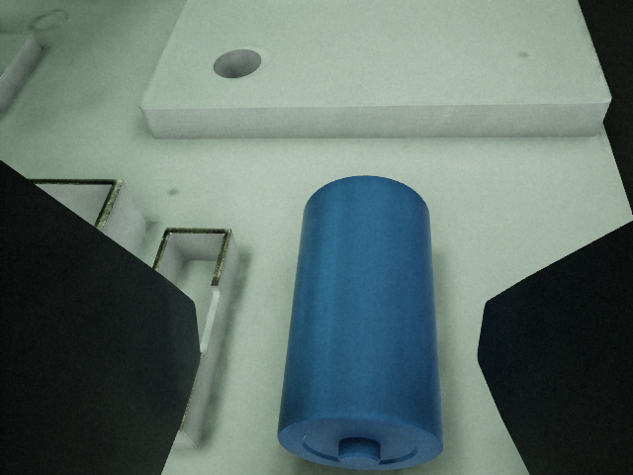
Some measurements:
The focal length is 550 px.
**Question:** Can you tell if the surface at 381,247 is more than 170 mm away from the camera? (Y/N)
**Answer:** N

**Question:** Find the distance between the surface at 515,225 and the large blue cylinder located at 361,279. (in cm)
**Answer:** 6.7 cm

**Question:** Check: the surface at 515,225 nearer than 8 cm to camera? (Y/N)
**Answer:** N

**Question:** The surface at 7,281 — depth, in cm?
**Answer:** 3.8 cm

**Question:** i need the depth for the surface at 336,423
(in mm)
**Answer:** 97 mm

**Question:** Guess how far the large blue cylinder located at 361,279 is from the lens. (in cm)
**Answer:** 11.2 cm

